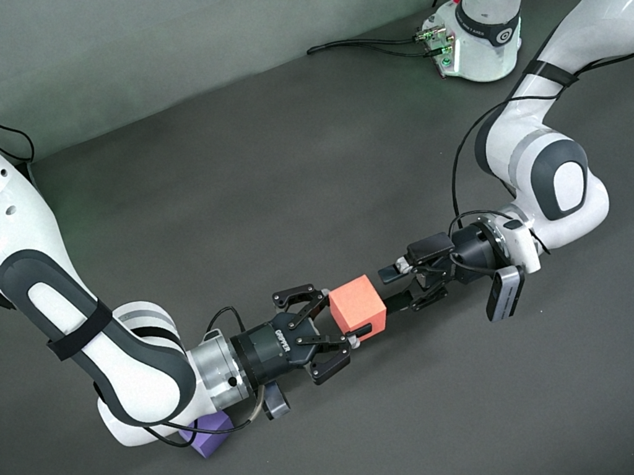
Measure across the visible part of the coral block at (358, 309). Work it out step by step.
Actual span ≈ 8.3 cm
Endpoints: (345, 284), (371, 335)
Span in pixels = sqrt((371 - 345)^2 + (335 - 284)^2) = 57 px
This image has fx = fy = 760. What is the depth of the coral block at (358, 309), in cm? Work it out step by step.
Distance from the camera = focal length * actual span / span in pixels = 760 * 8.3 / 57 = 110.7 cm
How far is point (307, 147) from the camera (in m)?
1.504
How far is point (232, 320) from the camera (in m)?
1.311
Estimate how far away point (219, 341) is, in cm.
98.2
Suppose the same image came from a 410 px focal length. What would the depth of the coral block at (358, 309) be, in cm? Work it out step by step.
Distance from the camera = focal length * actual span / span in pixels = 410 * 8.3 / 57 = 59.7 cm
